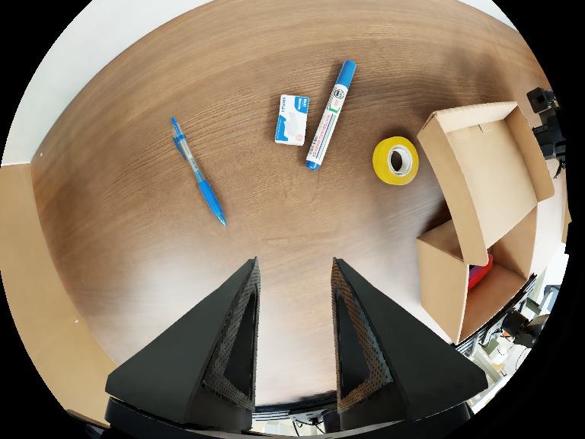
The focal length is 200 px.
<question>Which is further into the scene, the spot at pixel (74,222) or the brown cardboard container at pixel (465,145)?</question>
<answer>The spot at pixel (74,222)</answer>
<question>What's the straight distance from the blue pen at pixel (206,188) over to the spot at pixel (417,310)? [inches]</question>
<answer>Roughly 14.2 in</answer>
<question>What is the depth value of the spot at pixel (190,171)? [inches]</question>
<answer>Roughly 8.4 in</answer>
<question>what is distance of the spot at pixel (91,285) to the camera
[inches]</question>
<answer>Roughly 9.8 in</answer>
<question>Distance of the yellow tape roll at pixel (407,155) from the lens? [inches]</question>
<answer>Roughly 8.0 in</answer>
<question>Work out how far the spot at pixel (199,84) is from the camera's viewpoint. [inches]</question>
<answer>Roughly 7.5 in</answer>
